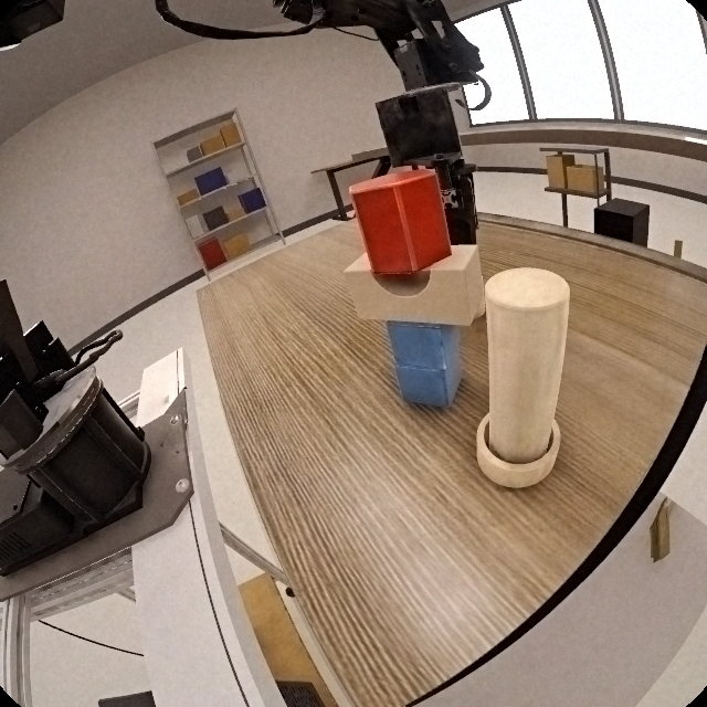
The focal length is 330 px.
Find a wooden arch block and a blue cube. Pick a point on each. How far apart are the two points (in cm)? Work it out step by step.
Wooden arch block: pixel (435, 302), depth ≈ 14.7 cm
Blue cube: pixel (409, 348), depth ≈ 17.1 cm
Offset in the image plane ≈ 2.2 cm
Depth offset = 17.1 − 14.7 = 2.4 cm
Straight-line distance = √(offset in the image plane² + depth offset²) = √(2.2² + 2.4²) = 3.3 cm
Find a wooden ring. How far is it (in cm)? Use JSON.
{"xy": [512, 472], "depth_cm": 12.6}
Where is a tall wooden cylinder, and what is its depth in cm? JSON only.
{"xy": [517, 363], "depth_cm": 10.2}
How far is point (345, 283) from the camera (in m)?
0.377
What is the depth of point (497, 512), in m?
0.126
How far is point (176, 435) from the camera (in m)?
0.227
